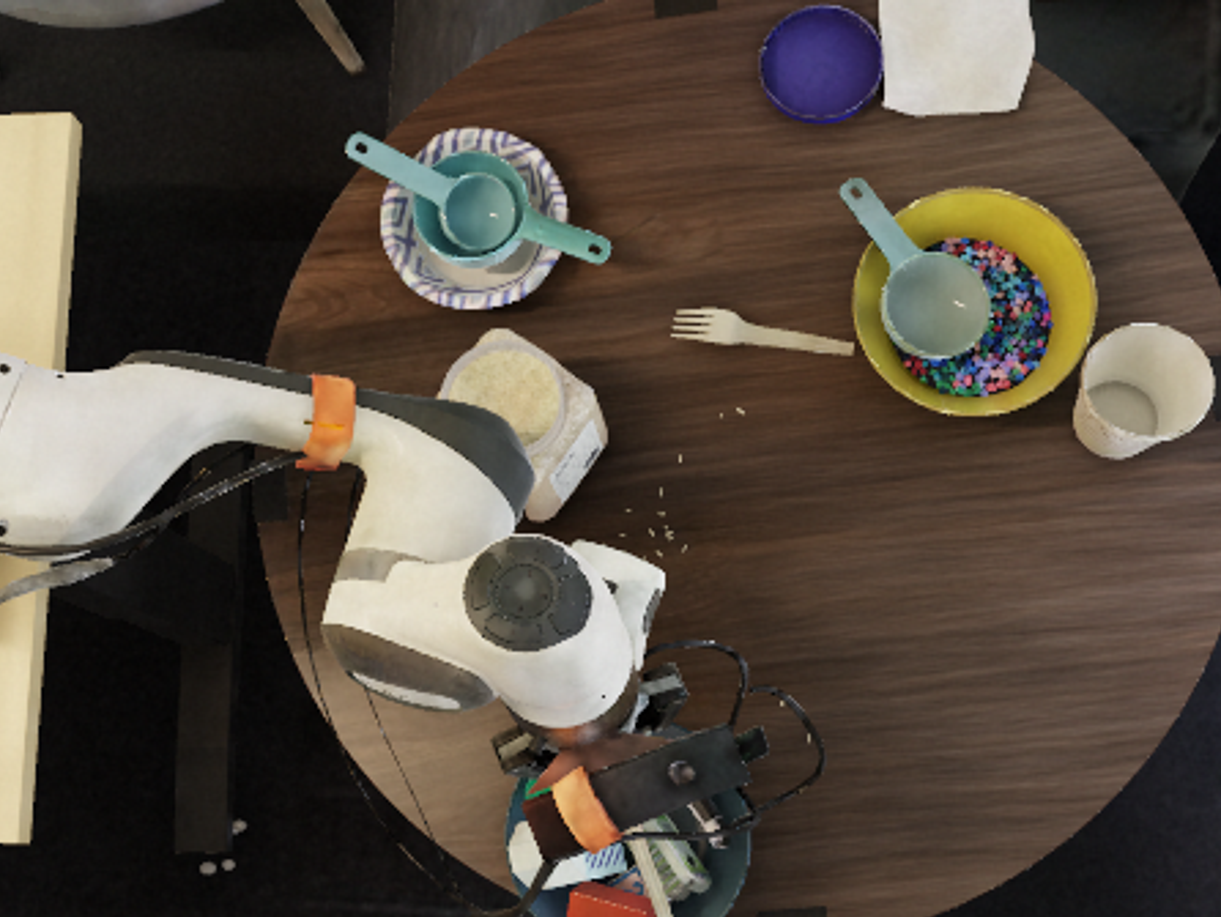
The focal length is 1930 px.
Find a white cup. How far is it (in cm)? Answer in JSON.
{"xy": [1162, 387], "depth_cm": 142.3}
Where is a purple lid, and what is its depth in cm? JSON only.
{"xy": [822, 80], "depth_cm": 153.8}
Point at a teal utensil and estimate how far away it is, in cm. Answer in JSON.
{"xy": [945, 286], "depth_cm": 145.8}
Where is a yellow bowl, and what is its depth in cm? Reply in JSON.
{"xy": [986, 212], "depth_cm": 145.5}
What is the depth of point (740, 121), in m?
1.54
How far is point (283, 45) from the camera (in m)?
2.80
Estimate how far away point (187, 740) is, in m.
2.48
